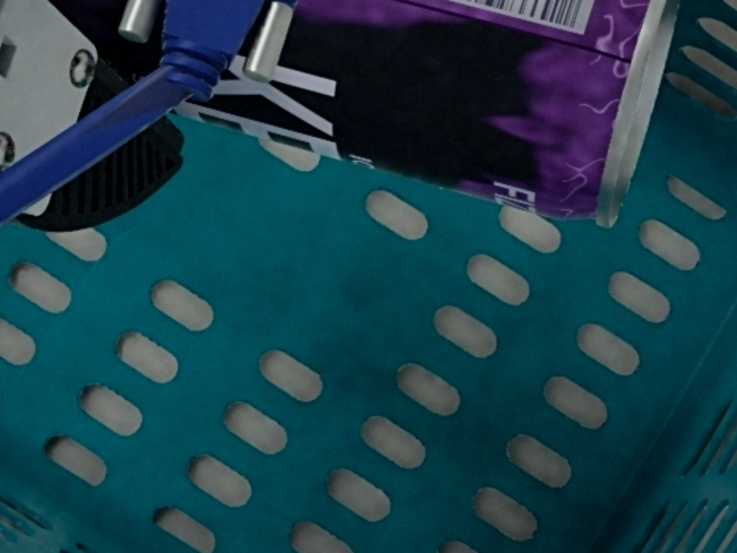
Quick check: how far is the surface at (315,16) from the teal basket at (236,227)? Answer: Around 0.212 m
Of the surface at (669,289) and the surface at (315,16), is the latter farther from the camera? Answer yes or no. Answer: No
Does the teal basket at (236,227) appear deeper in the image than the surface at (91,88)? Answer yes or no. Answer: Yes
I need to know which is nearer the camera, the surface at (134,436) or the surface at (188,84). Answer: The surface at (188,84)
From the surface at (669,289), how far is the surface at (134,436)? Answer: Around 0.159 m
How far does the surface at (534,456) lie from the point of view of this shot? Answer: Around 0.560 m
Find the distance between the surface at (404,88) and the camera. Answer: Around 0.361 m
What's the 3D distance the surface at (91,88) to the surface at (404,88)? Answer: Around 0.059 m
